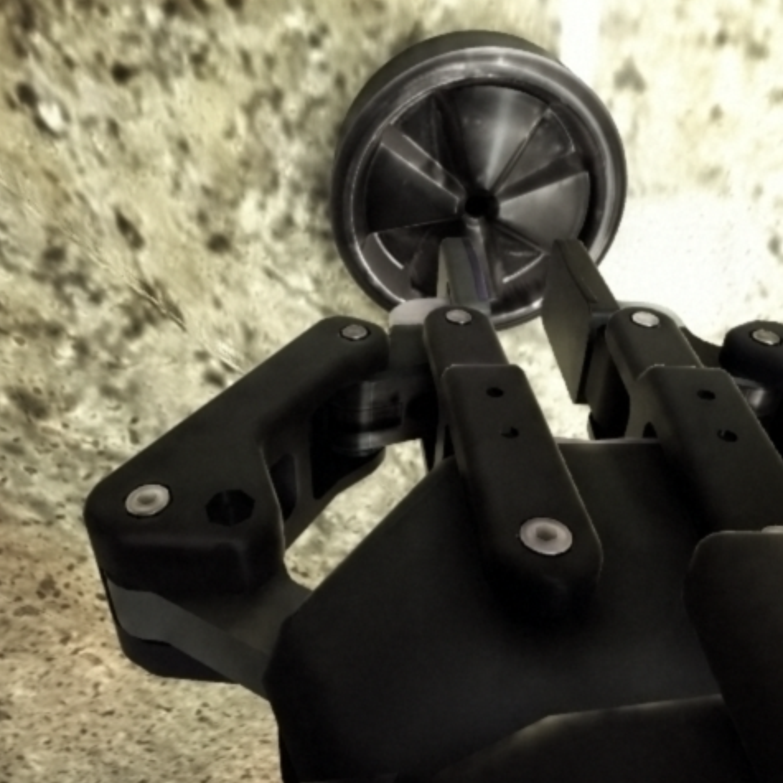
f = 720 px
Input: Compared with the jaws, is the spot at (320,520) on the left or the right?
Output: I'm going with left.
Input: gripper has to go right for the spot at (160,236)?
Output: no
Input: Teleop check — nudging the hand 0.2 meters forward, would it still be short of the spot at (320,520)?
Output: no
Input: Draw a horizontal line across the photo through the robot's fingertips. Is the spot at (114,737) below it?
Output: Yes.
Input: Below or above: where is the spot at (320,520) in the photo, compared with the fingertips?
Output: In the photo, the spot at (320,520) is below the fingertips.
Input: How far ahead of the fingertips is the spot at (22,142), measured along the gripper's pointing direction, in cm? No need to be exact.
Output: Something like 7 centimeters.
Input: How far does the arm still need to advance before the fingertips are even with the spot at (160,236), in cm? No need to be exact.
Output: 7 centimeters along the approach axis.
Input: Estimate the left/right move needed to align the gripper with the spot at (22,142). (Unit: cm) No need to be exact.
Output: Estimate: 14 centimeters to the left.
